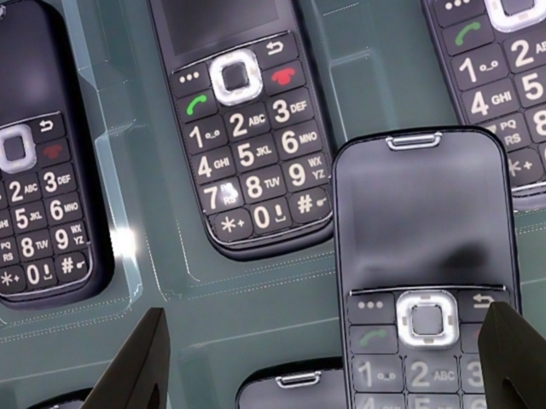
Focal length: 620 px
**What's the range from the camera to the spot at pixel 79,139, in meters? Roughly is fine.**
0.24

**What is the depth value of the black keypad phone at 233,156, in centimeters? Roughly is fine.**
22

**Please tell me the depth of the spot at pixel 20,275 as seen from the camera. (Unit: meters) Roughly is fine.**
0.24

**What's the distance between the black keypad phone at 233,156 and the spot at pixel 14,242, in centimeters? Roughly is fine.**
10

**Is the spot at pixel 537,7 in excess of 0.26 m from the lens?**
no

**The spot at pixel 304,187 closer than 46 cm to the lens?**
yes

